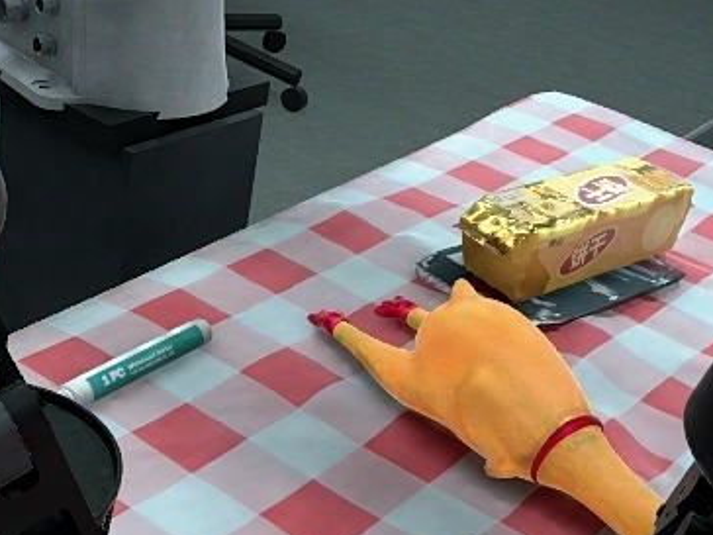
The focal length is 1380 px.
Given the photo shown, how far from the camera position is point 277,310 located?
79.5cm

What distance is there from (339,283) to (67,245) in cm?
29.0

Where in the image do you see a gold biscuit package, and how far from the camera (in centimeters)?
(606, 236), 86.1 centimeters

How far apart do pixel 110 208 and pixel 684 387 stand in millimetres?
430

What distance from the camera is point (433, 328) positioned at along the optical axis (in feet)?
2.324

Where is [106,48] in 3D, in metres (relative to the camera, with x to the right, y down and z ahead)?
(-0.174, -0.153, 0.962)

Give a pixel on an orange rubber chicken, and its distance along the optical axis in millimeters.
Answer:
(527, 381), 669 millimeters

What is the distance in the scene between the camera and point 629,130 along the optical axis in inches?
45.36

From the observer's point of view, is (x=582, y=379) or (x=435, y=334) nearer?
(x=435, y=334)

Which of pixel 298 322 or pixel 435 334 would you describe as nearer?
pixel 435 334

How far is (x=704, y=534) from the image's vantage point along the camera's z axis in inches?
16.06

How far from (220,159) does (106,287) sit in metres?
0.129

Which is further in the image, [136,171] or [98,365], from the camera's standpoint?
[136,171]

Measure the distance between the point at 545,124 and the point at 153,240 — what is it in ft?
1.111

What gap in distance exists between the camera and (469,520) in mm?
651

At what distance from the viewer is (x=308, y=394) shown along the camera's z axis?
28.33 inches

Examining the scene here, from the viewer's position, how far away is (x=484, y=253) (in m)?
0.825

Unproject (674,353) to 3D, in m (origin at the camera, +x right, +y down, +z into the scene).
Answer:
(0.190, 0.052, 0.827)

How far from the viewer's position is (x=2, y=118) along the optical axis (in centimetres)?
104.1
